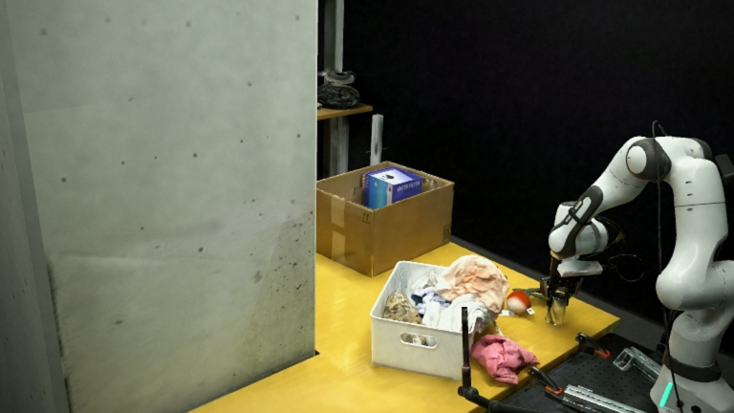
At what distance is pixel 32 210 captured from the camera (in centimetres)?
134.1

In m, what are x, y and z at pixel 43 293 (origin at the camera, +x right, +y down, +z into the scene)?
(-0.670, 0.179, 1.409)

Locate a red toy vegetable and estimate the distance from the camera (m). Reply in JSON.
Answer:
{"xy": [516, 303], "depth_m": 2.237}

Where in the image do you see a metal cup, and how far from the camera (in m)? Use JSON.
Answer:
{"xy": [559, 303], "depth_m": 2.176}

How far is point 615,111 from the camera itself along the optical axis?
11.788 ft

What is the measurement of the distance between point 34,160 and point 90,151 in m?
0.106

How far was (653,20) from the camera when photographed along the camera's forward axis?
334.3 cm

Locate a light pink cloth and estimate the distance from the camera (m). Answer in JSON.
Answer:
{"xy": [476, 278], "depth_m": 1.984}

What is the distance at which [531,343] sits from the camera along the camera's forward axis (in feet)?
6.902

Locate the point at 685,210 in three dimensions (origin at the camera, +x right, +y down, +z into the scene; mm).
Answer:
(753, 10, 1607)

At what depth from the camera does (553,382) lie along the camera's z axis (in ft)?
6.115

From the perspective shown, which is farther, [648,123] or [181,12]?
[648,123]

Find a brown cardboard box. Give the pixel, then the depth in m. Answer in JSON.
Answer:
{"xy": [422, 232], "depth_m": 2.614}

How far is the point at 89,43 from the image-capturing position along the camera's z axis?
4.301ft

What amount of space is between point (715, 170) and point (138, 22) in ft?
4.363

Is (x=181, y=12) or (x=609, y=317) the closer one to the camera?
(x=181, y=12)

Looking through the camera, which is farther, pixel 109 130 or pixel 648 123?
pixel 648 123

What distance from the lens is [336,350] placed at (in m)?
2.030

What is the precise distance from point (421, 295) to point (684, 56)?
6.879 ft

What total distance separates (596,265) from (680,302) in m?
0.521

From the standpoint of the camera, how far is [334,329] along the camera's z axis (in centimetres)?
213.8
